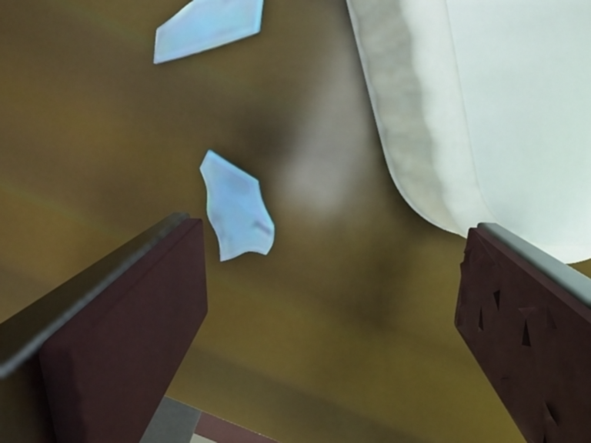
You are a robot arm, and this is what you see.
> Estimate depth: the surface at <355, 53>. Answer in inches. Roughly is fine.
7 in.
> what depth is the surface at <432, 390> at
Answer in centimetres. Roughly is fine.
22 cm.
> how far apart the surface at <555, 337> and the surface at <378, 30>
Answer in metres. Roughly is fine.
0.12 m.
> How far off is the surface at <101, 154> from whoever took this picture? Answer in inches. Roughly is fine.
7 in.
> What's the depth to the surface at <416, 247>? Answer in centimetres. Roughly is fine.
19 cm.
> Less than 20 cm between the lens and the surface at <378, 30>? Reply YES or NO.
YES.
